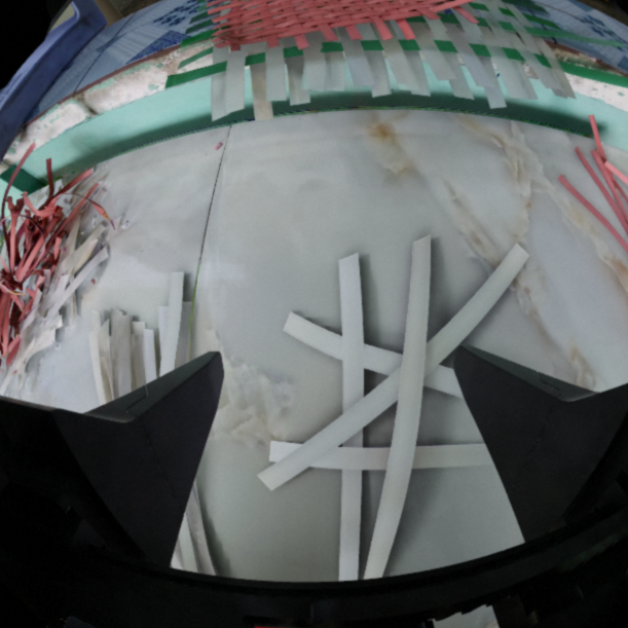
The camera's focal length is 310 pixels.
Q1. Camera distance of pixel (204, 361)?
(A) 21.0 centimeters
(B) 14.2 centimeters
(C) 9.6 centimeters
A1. (C) 9.6 centimeters

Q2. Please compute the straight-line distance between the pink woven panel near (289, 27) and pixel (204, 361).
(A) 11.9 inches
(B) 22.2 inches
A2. (A) 11.9 inches

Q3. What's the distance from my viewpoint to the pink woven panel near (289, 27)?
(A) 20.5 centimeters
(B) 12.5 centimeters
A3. (A) 20.5 centimeters

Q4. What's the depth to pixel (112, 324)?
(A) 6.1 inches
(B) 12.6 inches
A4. (B) 12.6 inches

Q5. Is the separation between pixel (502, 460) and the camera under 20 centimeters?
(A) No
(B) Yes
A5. (B) Yes

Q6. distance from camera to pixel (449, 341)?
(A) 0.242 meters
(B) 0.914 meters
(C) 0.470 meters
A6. (A) 0.242 meters

